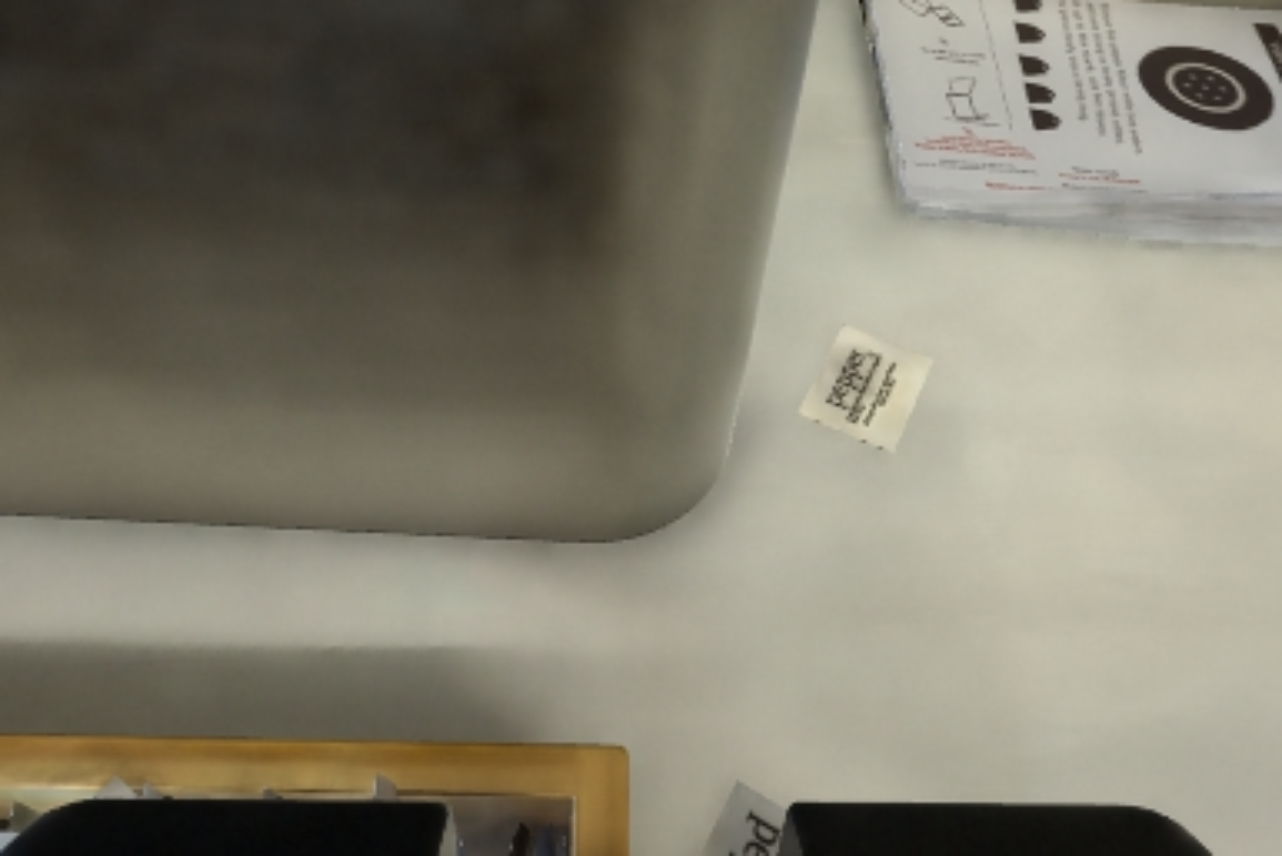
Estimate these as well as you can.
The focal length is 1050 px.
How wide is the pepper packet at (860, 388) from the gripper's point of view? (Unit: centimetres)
Roughly 2.6 centimeters.
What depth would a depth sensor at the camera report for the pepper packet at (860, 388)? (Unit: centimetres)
Roughly 28.1 centimeters.
